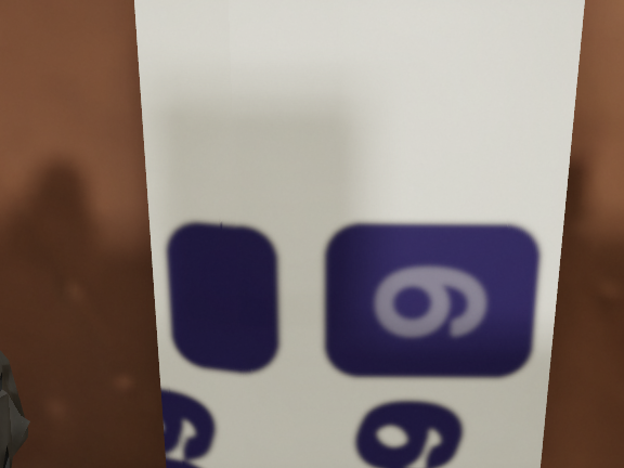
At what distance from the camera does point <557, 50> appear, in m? roughly 0.108 metres
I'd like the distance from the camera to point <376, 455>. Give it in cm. roughly 12.8 centimetres
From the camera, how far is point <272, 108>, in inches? roughly 4.4 inches
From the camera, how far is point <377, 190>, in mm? roughly 115 millimetres
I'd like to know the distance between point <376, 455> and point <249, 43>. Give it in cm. roughly 6.1 centimetres
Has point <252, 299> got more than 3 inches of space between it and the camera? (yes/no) yes
